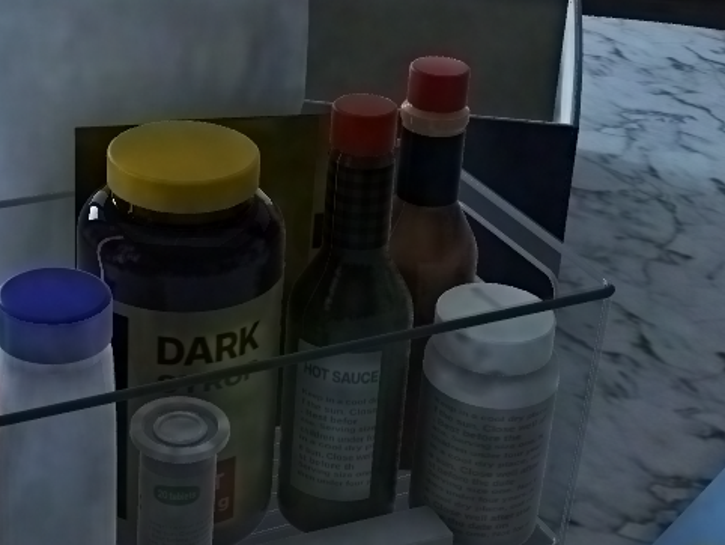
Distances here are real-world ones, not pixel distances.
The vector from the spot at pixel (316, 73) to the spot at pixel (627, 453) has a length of 409 millimeters.
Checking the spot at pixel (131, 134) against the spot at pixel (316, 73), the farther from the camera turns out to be the spot at pixel (316, 73).
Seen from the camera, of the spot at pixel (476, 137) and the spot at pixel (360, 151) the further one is the spot at pixel (476, 137).
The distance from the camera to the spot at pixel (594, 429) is 727 millimeters.
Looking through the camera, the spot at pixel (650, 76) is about 1150 millimeters away.
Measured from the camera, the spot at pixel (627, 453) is 711 millimeters away.
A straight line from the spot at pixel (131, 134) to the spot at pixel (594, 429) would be 275 millimeters long.
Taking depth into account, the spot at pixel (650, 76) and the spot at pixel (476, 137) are 438 millimeters apart.
